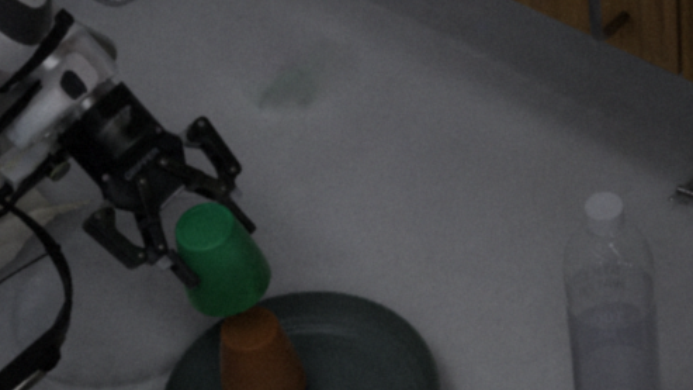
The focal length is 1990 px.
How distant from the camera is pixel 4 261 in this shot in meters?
1.946

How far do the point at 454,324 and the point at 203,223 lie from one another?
0.291m

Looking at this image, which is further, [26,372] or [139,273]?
[139,273]

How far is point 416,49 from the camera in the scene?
6.885 ft

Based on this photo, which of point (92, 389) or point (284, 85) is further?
point (284, 85)

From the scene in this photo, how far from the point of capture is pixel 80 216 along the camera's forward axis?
199.8 cm

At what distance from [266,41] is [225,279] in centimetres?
53.0

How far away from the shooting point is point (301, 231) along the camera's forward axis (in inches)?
76.36

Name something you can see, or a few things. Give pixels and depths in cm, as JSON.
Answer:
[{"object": "green cup", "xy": [214, 237], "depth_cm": 165.3}, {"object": "water bottle", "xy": [593, 286], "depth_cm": 152.7}]

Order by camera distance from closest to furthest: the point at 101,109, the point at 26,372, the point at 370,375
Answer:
the point at 26,372, the point at 101,109, the point at 370,375

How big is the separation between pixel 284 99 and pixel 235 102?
5.2cm

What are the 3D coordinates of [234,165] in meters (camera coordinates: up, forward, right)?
(0.025, 1.697, -0.096)

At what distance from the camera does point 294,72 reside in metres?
2.102

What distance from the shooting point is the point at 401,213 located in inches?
76.27

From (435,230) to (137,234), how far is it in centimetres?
29.7

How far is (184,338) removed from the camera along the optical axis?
186.5cm

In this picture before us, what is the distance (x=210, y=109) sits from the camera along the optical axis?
2.081 metres

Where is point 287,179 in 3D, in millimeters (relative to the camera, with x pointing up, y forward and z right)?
(15, 1992, -59)
